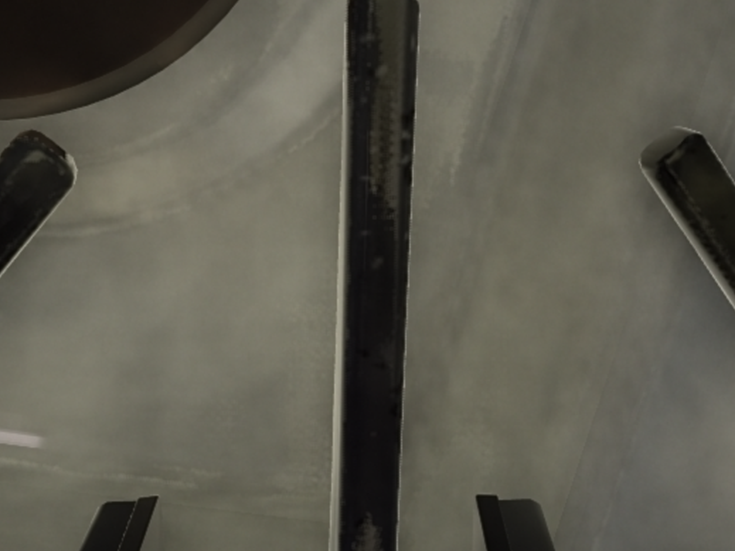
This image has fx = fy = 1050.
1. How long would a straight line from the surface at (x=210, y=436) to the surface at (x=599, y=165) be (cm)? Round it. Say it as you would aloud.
Eight centimetres
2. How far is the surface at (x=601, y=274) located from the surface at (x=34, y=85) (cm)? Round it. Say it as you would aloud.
Eight centimetres
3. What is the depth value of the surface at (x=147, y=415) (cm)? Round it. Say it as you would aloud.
Seventeen centimetres
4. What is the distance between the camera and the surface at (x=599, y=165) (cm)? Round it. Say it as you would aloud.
Sixteen centimetres
